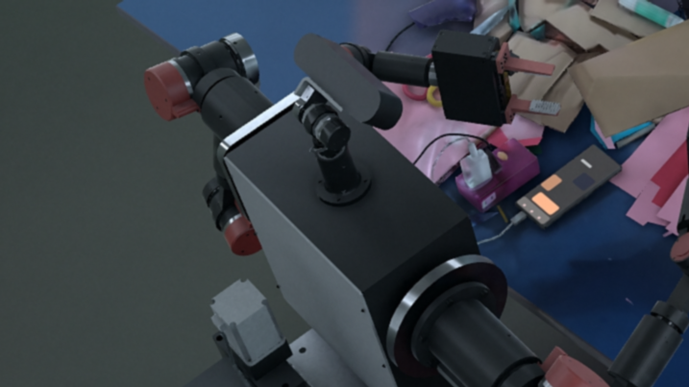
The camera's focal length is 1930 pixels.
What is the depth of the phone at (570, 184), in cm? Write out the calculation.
Actual size ≈ 16.1 cm
Edge pixels: (527, 216), (609, 156)
Apparent size = √((609 − 527)² + (216 − 156)²) = 102 px
Depth = focal length × actual size / apparent size = 1930 × 16.1 / 102 = 304.6 cm
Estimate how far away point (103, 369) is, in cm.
394.7
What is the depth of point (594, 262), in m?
2.85
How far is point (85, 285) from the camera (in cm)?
408.8
